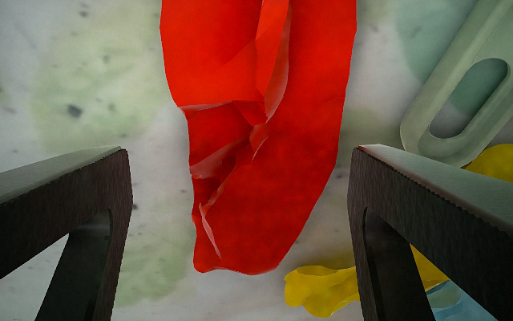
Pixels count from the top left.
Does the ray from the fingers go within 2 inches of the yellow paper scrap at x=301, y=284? No.
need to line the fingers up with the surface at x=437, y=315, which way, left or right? Right.
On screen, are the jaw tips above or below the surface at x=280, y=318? Above.
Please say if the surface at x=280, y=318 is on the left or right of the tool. Right.
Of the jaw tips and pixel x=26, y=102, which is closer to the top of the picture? Pixel x=26, y=102.
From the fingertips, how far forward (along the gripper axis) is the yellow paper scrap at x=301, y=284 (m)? 0.036 metres.
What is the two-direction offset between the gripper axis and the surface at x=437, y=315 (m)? Right: 0.062 metres and down: 0.074 metres.
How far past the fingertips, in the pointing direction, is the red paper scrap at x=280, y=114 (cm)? 1.7 centimetres.
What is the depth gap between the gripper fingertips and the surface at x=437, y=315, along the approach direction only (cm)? 3.7 centimetres.
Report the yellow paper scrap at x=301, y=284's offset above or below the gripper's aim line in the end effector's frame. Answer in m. Down: 0.059 metres.
